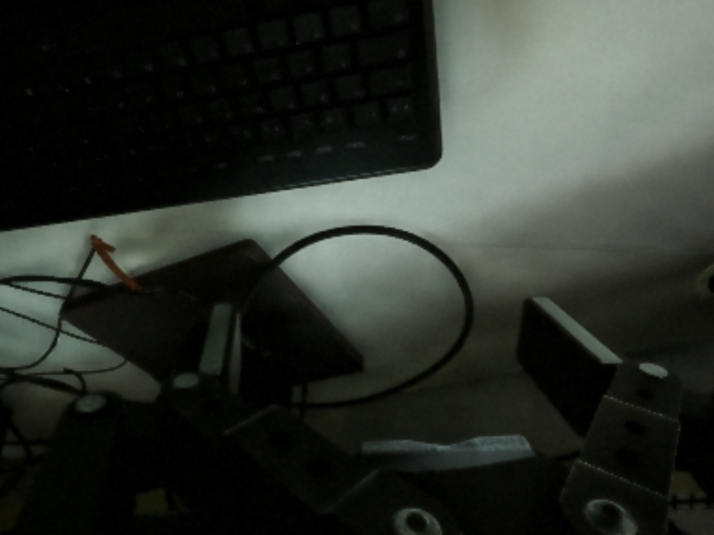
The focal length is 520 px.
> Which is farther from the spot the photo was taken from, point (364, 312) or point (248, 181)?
Point (364, 312)
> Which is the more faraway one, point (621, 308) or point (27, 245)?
Point (621, 308)
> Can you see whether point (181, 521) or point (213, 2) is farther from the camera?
Point (181, 521)
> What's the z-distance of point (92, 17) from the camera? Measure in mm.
250 mm
